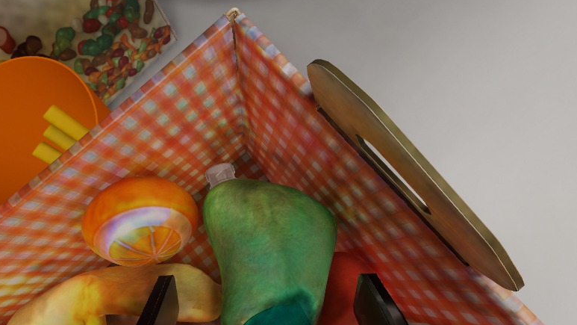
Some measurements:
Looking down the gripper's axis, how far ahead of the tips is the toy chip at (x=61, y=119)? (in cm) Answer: Something like 7.4 centimeters.
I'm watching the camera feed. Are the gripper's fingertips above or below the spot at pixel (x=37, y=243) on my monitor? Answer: In the 2D image, the gripper's fingertips are below the spot at pixel (x=37, y=243).
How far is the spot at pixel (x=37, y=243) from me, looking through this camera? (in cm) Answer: About 14.1 centimeters from the camera.
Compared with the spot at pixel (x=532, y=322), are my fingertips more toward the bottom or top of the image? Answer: The fingertips are nearer the top of the image than the spot at pixel (x=532, y=322).
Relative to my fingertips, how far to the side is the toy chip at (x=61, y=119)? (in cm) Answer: 12.2 centimeters to the left to line up with the toy chip at (x=61, y=119).
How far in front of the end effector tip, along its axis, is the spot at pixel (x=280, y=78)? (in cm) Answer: 1.3 centimeters ahead.
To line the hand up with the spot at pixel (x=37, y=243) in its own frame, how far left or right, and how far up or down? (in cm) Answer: The in-plane displacement from the gripper axis to the spot at pixel (x=37, y=243) amounts to 11.0 centimeters to the left and 1.0 centimeters up.
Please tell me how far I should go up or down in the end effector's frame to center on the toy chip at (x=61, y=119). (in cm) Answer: Estimate: 6.0 centimeters up.
